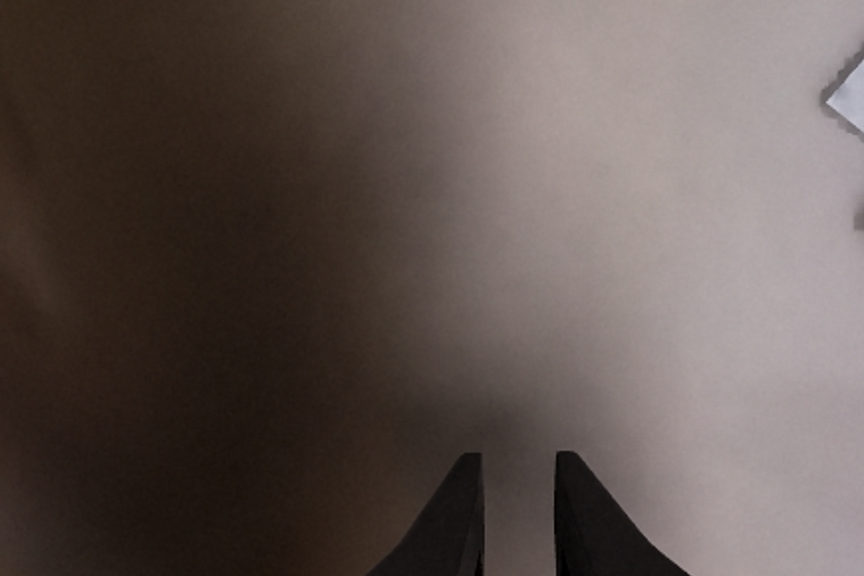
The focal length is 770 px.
Along the gripper's axis, how far is the spot at pixel x=837, y=106 ahead of the jaws? I need it in cm.
0.7 cm.
Where's the spot at pixel x=837, y=106 relative to the claw, left or right?
Right.
